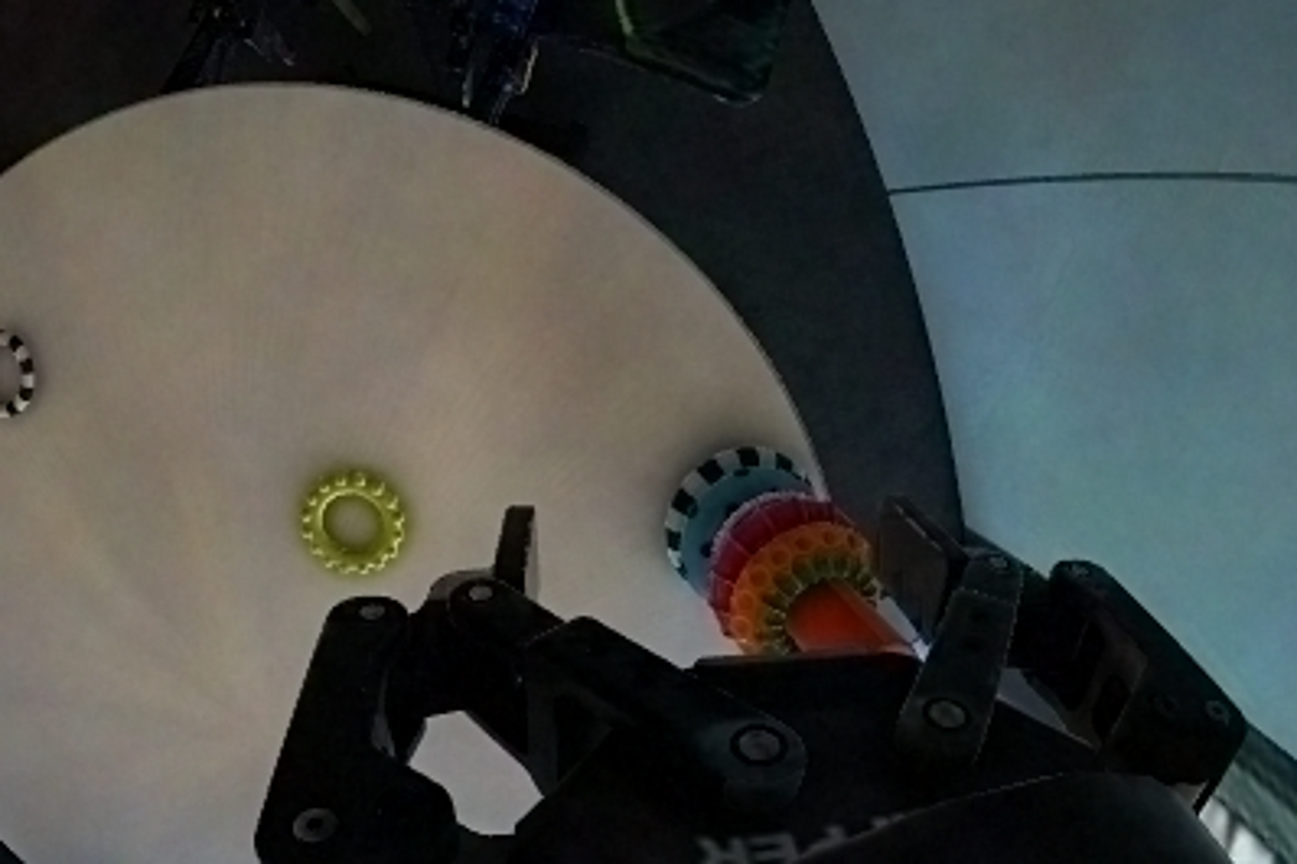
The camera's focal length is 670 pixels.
Q: The blue ring seen at (702, 536) and the green ring seen at (790, 588): which one is nearer to the camera?
A: The green ring
Q: How about the yellow-green ring seen at (311, 513), does it exceed 1 inch across? Return a boolean.
A: True
Q: Can you see whether the yellow-green ring seen at (311, 513) or the orange ring seen at (764, 578) is farther from the camera?
A: The yellow-green ring
